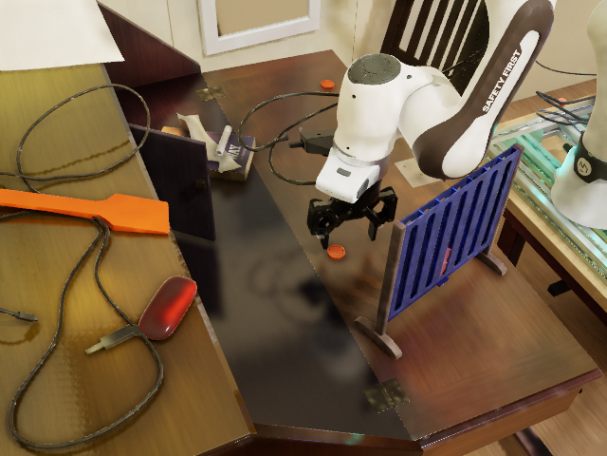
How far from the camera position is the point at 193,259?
1.134 metres

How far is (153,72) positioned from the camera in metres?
1.467

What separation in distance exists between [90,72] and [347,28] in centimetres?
127.5

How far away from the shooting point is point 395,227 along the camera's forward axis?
2.829 ft

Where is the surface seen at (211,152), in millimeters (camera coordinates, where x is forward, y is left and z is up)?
(1274, 175, 144)

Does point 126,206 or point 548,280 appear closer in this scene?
point 126,206

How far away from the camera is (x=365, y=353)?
3.328 feet

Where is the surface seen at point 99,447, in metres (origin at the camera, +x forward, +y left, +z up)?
(0.641, 0.197, -0.211)

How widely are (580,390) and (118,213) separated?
2.526 feet

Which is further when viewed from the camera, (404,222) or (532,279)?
(532,279)

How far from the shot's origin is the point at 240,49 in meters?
2.063

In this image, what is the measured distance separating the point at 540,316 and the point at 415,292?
22.7cm

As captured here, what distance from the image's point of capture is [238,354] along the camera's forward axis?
100.7 centimetres

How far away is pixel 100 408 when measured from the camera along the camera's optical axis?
669 mm

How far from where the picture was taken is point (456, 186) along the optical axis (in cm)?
92.9

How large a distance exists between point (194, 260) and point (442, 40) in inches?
43.85

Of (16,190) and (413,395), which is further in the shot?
(413,395)
